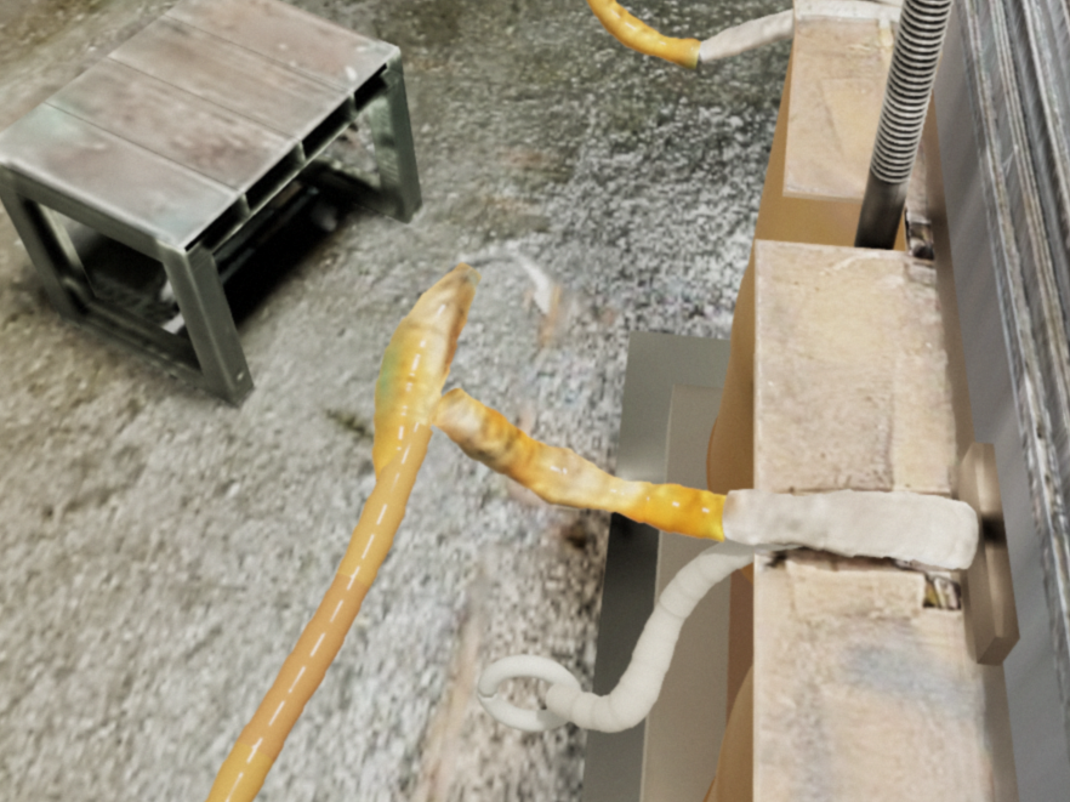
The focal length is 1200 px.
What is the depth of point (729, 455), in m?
0.57
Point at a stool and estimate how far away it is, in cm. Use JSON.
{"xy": [199, 164], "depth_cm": 80.0}
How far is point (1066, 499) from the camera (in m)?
0.24
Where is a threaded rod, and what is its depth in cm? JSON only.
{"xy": [906, 111], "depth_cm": 30.6}
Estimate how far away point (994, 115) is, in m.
0.32
